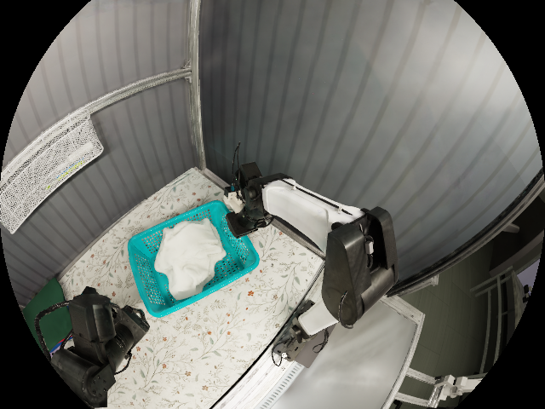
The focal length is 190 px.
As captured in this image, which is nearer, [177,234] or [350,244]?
[350,244]

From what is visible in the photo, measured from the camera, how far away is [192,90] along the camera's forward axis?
0.56 metres

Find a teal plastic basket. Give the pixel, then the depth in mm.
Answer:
(138, 248), 481 mm

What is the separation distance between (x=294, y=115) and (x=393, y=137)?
24.3 centimetres

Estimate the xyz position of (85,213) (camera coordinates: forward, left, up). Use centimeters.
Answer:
(44.9, 68.9, -3.3)

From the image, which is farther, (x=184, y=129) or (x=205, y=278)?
(x=184, y=129)

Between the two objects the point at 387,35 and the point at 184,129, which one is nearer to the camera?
the point at 387,35

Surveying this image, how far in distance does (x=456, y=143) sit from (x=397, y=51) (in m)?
0.20

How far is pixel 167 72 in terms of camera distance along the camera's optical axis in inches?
17.52

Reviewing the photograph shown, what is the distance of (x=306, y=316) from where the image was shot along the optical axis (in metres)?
0.34

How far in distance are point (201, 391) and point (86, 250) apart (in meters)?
0.67

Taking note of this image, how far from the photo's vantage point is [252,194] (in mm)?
351

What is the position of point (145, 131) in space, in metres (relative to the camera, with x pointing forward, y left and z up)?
(0.528, 0.452, 0.258)

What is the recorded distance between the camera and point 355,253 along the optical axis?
0.17m

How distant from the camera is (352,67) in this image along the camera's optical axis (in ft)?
0.91

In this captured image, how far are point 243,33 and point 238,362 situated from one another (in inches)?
35.18

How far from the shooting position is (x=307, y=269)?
0.62 metres

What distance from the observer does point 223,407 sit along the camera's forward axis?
0.29 metres
